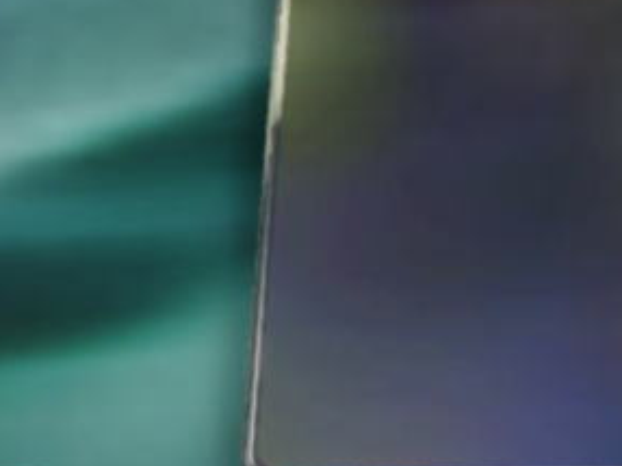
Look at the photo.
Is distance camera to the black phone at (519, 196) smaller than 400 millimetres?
Yes.
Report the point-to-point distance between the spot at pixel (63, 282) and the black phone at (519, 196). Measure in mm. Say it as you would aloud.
Seventy-six millimetres.
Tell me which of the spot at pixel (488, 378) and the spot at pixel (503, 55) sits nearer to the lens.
The spot at pixel (488, 378).
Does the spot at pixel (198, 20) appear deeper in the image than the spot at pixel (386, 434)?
Yes.
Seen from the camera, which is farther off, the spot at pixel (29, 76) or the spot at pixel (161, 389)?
The spot at pixel (29, 76).
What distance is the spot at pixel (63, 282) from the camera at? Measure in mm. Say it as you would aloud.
Two hundred thirty-five millimetres.
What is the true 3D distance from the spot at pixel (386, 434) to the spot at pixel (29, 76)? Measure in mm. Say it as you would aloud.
One hundred nine millimetres.
